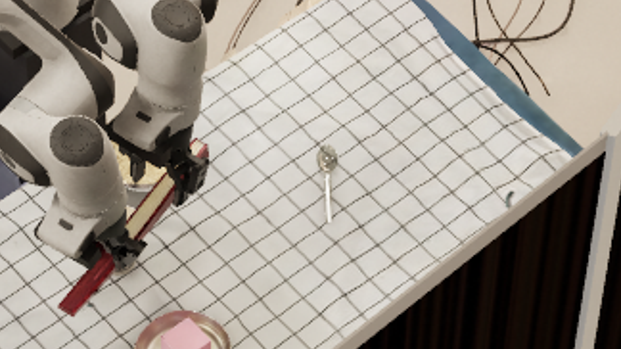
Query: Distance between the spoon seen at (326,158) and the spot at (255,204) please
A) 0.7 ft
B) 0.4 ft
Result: B)
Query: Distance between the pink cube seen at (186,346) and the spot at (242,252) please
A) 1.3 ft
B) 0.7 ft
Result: B)
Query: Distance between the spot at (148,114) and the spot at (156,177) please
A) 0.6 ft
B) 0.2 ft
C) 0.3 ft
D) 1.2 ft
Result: D)
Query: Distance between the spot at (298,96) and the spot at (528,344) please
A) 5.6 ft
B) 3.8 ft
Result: B)
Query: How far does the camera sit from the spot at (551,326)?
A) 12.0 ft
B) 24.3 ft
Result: A)
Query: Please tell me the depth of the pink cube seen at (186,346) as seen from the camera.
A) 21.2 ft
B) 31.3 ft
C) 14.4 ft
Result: C)
